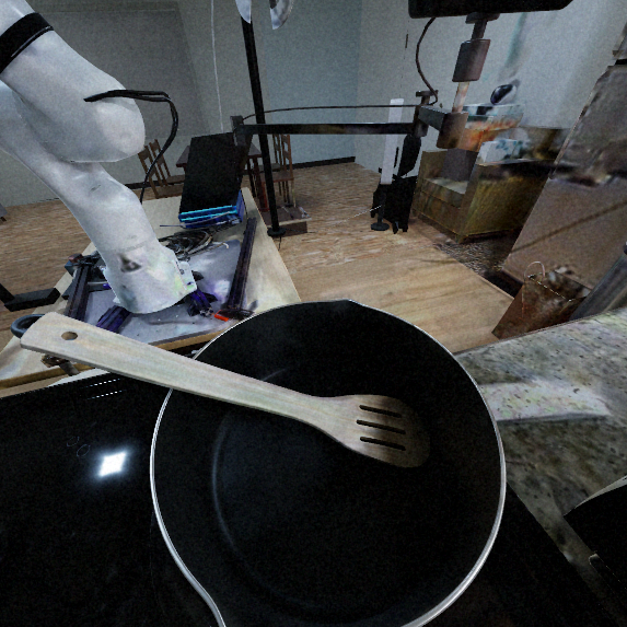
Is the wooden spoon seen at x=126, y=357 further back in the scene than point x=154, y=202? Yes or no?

No.

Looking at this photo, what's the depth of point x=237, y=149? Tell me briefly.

Somewhere near 95 cm.

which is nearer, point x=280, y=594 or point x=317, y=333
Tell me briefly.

Point x=280, y=594, I think.

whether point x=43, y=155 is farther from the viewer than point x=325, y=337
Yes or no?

Yes.

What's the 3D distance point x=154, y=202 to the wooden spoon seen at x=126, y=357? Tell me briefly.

It comes to 149 cm.

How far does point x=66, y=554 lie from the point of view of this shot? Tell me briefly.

It's 18 cm away.

